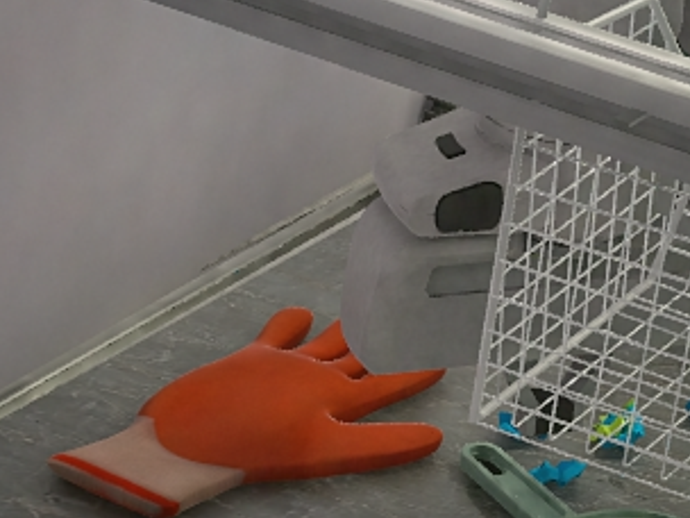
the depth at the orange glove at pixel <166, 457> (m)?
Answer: 1.65 m.
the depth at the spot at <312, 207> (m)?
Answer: 2.05 m.
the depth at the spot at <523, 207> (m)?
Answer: 1.55 m.
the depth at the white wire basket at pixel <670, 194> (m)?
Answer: 1.16 m.
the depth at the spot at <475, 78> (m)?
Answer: 1.17 m.
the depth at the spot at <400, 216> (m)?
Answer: 1.55 m.
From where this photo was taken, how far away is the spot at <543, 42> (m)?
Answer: 1.15 m.
